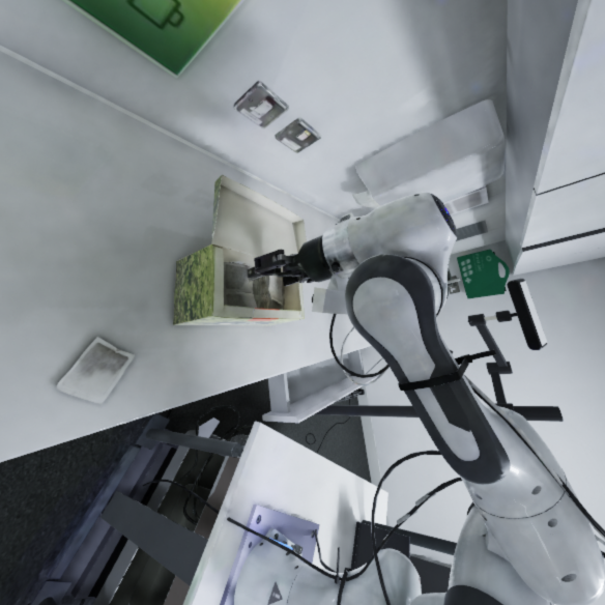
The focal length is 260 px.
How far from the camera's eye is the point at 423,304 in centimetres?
24.9

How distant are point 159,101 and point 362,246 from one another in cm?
50.7

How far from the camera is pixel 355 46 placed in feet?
1.337

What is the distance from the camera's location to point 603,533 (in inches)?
9.98

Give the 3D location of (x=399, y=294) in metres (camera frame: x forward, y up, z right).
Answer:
(0.251, 0.012, 0.100)

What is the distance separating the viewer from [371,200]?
0.839 meters

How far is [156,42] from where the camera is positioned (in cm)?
40.4

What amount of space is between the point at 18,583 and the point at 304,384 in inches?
39.84

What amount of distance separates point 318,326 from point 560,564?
2.256ft

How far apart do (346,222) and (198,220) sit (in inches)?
15.40

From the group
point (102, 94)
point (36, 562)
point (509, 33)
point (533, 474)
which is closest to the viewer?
point (533, 474)

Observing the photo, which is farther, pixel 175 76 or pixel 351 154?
pixel 351 154

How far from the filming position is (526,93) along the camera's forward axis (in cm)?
38.4

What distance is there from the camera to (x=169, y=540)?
0.844m

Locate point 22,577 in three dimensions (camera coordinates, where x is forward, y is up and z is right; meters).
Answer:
(1.053, -0.815, -0.828)

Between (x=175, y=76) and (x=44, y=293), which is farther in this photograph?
(x=175, y=76)

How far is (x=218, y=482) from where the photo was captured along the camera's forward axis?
1034 millimetres
